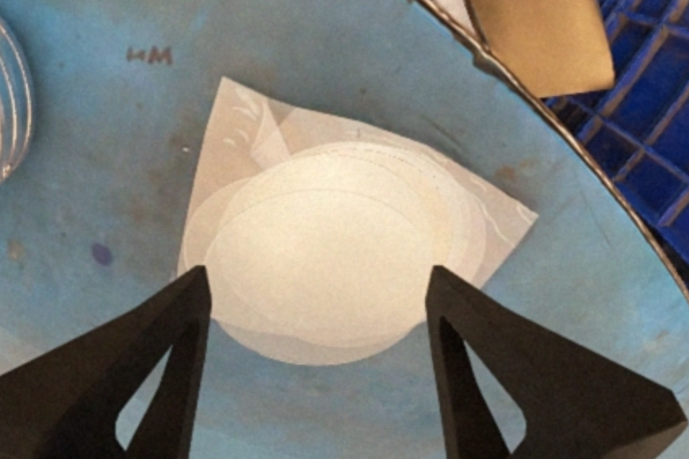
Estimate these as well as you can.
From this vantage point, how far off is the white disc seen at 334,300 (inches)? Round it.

About 5 inches.

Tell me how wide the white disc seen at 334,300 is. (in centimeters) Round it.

Probably around 6 centimeters.

